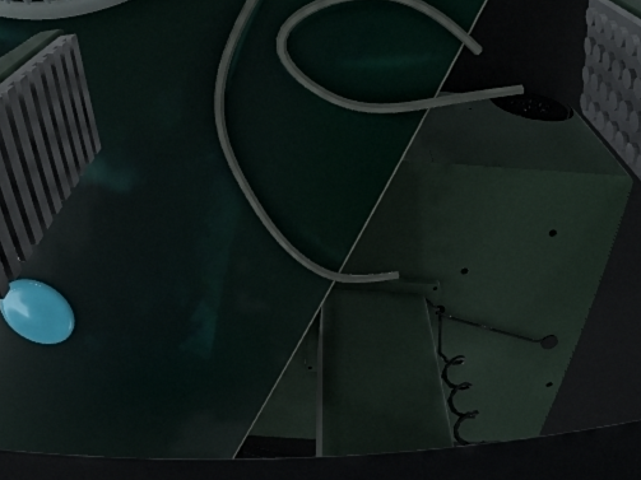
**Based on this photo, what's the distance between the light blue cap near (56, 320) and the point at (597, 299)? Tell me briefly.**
1232 mm

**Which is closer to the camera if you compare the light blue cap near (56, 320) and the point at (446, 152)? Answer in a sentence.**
The light blue cap near (56, 320) is the nearer one.

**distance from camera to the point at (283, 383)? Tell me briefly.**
Roughly 1022 mm from the viewpoint.

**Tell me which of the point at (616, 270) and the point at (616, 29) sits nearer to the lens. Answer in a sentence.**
Pretty sure it's the point at (616, 29).

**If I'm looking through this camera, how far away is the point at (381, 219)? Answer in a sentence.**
It's roughly 851 mm from the lens.

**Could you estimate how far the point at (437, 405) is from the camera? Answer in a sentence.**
The camera is 728 mm from the point at (437, 405).

